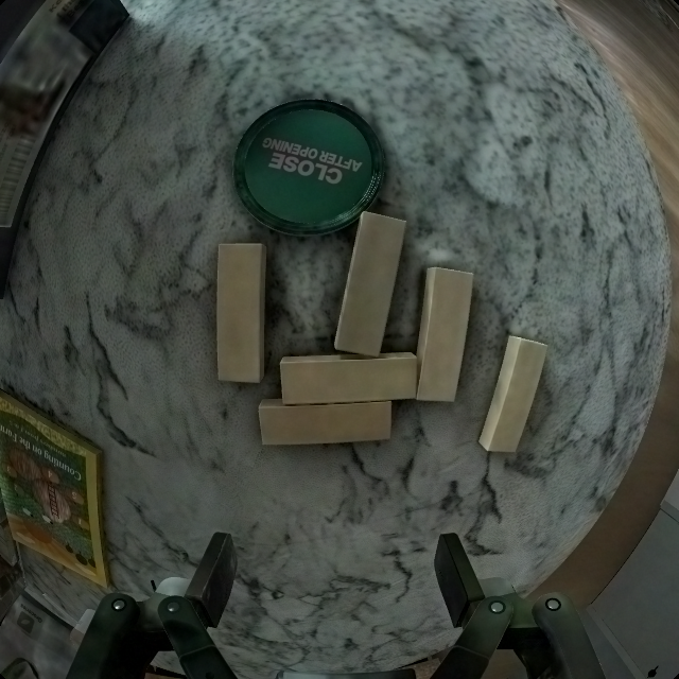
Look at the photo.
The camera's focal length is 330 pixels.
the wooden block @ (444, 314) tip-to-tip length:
2.9 inches
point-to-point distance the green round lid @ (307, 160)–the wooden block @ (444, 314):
4.6 inches
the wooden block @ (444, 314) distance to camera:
6.8 inches
